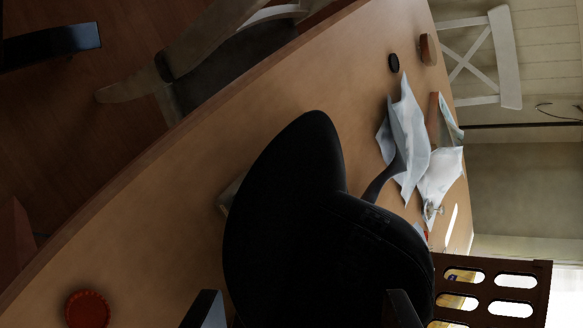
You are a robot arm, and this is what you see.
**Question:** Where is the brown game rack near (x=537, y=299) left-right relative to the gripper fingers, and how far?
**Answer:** I'd say 24 cm to the right.

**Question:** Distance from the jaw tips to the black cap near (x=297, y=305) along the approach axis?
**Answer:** 10 cm or so.

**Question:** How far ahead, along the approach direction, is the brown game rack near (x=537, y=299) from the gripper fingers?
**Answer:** I'd say 15 cm.

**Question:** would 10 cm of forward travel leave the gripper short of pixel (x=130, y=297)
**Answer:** No

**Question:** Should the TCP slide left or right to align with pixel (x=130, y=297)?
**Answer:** Left, that's it.

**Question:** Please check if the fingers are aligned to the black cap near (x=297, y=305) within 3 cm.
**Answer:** No

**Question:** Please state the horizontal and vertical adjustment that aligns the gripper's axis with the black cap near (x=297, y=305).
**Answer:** The gripper should go 1 cm to the left and 7 cm down.

